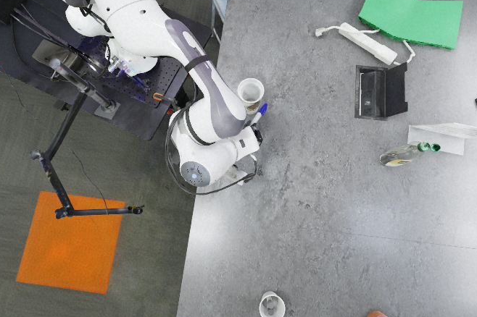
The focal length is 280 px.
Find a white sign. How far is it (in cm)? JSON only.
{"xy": [454, 133], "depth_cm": 102.3}
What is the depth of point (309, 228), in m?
1.021
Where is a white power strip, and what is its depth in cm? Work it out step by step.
Position in the image: (375, 46)
Edges: (350, 33), (393, 59)
Size in pixels = √((393 - 350)² + (59 - 33)²) = 50 px
Physical size ≈ 19.7 cm
Distance from the camera = focal length × physical size / size in pixels = 280 × 19.7 / 50 = 110.3 cm
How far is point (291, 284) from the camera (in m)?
0.982
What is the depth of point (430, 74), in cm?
114.6
